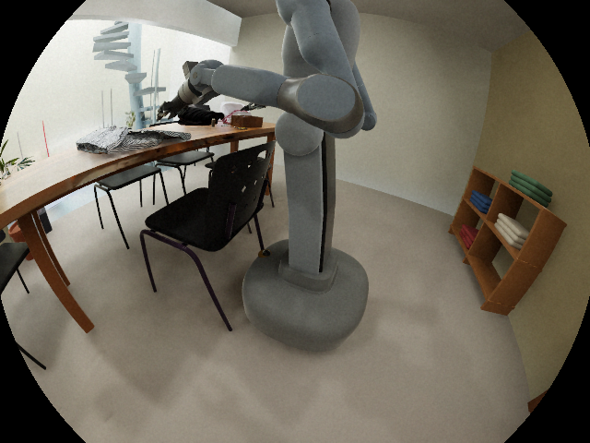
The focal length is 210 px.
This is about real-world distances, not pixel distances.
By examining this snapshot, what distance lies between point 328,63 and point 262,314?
0.80 metres

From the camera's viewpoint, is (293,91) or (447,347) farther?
(447,347)

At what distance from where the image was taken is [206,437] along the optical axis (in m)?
0.41

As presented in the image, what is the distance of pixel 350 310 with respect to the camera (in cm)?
74.4

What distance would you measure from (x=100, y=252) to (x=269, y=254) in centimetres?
130.8

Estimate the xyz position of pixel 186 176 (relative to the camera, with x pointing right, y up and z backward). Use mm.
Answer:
(-1445, 597, -2500)

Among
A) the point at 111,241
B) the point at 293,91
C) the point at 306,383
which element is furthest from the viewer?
the point at 111,241

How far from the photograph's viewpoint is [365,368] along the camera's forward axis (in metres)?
0.75

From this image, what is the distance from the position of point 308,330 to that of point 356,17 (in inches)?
40.86

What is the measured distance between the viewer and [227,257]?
4.284 feet

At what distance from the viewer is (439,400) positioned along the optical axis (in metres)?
0.55

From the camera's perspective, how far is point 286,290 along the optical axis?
0.79 m

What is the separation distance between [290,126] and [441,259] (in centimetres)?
179.3

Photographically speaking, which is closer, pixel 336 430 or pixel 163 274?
pixel 336 430

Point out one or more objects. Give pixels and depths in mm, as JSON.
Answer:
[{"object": "wooden box", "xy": [258, 120], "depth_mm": 1404}, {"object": "chair", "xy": [199, 209], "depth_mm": 872}]

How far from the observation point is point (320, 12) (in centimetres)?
27.0

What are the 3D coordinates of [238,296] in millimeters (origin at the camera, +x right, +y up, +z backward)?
(-303, -401, -1043)

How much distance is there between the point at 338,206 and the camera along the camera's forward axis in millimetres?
2245
